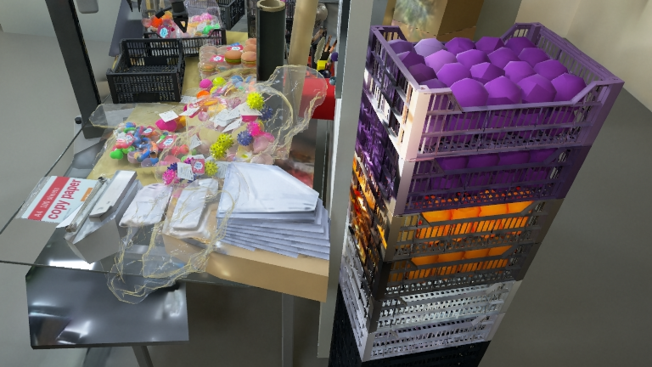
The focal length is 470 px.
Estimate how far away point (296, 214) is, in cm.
129.0
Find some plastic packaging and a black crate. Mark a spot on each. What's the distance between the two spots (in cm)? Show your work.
Plastic packaging: pixel (193, 218), depth: about 112.6 cm
Black crate: pixel (190, 54), depth: about 235.4 cm
Gap in the image plane: about 81.6 cm
Depth gap = 235.4 - 112.6 = 122.8 cm
Total distance = sqrt(gap in the image plane^2 + depth gap^2) = sqrt(81.6^2 + 122.8^2) = 147.4 cm
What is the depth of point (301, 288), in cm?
127.0
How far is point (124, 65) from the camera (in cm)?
219.3
